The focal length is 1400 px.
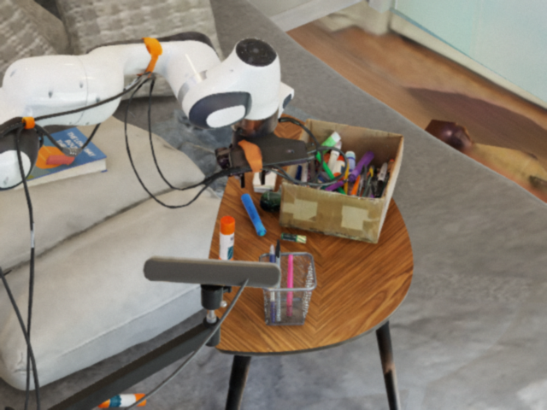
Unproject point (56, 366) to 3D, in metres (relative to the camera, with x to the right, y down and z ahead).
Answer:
(-0.456, 0.339, 2.952)

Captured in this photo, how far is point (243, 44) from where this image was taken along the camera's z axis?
2341 millimetres

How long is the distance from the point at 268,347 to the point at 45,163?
3.146ft

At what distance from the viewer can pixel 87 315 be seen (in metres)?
2.986

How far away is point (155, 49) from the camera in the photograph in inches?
92.52

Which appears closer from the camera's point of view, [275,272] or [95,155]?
[275,272]

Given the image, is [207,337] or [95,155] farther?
[95,155]

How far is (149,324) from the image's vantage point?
3.099 metres

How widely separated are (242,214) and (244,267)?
3.346 ft

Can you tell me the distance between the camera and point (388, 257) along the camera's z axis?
270.0cm

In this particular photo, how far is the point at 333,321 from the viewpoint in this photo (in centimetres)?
254.9

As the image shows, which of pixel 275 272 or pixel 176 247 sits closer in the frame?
pixel 275 272

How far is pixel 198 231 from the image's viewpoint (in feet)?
10.485

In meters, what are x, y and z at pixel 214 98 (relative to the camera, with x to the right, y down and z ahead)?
(-0.098, -0.176, 2.324)

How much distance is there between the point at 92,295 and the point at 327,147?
0.792 metres

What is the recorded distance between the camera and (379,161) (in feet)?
9.483

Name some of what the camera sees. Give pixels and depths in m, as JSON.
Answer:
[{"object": "blue marker", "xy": [248, 203], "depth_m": 2.784}, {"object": "glue stick", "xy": [226, 247], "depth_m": 2.624}, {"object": "cardboard box", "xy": [334, 220], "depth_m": 2.716}, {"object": "grey mesh cup", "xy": [286, 319], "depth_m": 2.542}]

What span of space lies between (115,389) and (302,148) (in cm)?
81.2
